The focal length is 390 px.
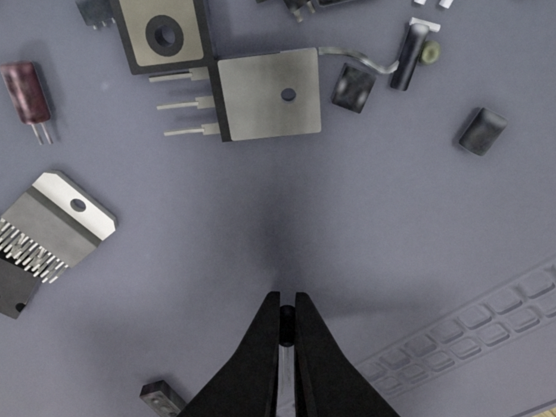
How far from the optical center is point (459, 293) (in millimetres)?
106

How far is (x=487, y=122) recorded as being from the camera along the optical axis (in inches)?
2.95

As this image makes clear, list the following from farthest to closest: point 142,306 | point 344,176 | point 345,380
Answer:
point 142,306 → point 344,176 → point 345,380

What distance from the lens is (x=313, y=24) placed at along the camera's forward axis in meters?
0.07

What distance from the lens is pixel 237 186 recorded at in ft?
0.29

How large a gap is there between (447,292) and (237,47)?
82 mm

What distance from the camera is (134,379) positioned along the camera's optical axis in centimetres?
12.9

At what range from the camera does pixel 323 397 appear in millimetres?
60

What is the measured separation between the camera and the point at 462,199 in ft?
0.30

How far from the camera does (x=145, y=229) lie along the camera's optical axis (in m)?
0.10

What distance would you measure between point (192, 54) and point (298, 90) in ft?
0.07

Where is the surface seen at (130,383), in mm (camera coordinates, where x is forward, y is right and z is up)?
(130, -51, -60)

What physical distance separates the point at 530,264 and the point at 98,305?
0.12 m

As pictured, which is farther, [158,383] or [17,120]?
[158,383]

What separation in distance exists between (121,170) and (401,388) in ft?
0.37

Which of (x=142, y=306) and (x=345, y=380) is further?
(x=142, y=306)

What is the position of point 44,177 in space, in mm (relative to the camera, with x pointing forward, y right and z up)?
(87, -53, 7)
